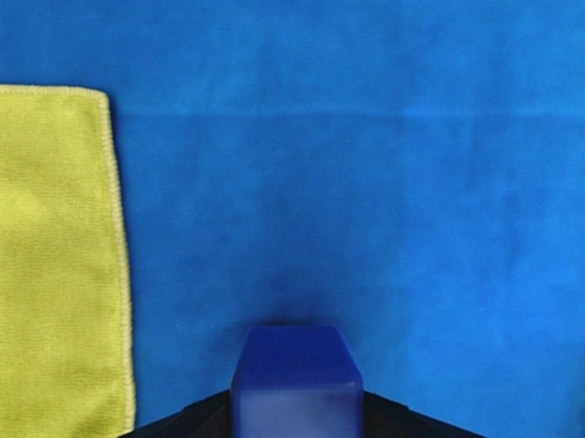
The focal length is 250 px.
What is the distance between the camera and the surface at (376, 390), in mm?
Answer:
138 mm
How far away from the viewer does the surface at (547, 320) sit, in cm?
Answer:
13.8 cm
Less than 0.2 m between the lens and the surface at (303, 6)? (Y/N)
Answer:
Y
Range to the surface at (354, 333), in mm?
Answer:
138 mm
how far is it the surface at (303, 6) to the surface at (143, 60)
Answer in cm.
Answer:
9.4 cm
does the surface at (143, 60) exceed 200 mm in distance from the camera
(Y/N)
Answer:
N
